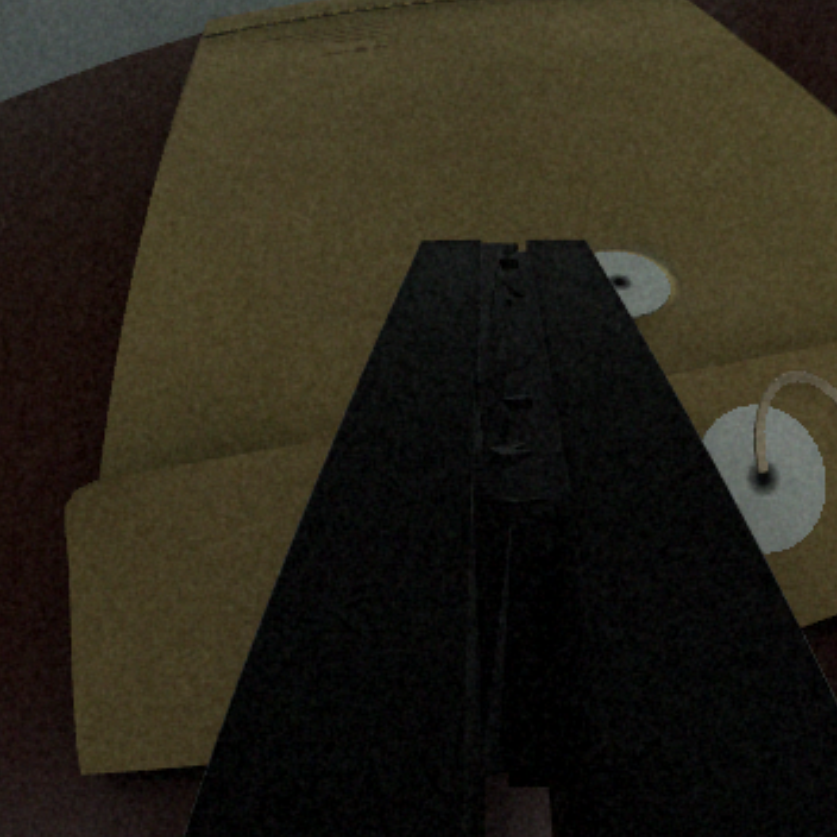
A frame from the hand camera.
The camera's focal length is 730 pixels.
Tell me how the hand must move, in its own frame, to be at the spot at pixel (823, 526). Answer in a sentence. The displacement from the fingertips to the spot at pixel (823, 526) in the end-effector frame is 5.5 centimetres to the right, 3.7 centimetres down and 1.6 centimetres forward.
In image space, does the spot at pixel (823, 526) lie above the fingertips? No.
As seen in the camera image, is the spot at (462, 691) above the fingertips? No.
